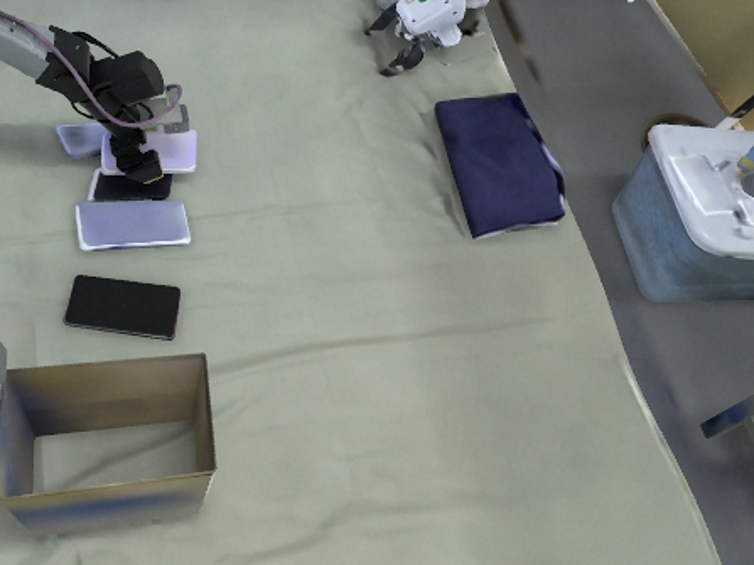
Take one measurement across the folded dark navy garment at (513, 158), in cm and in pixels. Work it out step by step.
Real span ~ 19.9 cm
Endpoints: (453, 176), (548, 148)
Span in the image = sqrt((548 - 453)**2 + (176 - 148)**2) = 99 px
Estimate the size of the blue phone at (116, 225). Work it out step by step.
Real span ~ 17.8 cm
Endpoints: (75, 227), (187, 222)
Span in the image = sqrt((187 - 75)**2 + (227 - 222)**2) = 112 px
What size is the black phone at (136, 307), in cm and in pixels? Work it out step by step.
Real span ~ 17.0 cm
Endpoints: (67, 298), (178, 314)
Span in the image = sqrt((178 - 67)**2 + (314 - 298)**2) = 112 px
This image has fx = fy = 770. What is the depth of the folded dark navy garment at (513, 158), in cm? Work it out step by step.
Depth = focal length * real span / span in the image = 770 * 19.9 / 99 = 154.8 cm
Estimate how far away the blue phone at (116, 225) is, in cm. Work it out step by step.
Depth = focal length * real span / span in the image = 770 * 17.8 / 112 = 122.4 cm
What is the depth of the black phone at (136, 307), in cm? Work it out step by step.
Depth = focal length * real span / span in the image = 770 * 17.0 / 112 = 116.9 cm
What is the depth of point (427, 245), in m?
1.41
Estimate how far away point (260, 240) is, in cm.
133.2
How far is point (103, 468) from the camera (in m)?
1.08
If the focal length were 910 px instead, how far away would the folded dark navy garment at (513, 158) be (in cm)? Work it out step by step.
Depth = focal length * real span / span in the image = 910 * 19.9 / 99 = 182.9 cm
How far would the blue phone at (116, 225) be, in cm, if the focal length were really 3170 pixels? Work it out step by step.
Depth = focal length * real span / span in the image = 3170 * 17.8 / 112 = 503.8 cm
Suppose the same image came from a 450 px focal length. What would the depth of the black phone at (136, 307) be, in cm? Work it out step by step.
Depth = focal length * real span / span in the image = 450 * 17.0 / 112 = 68.3 cm
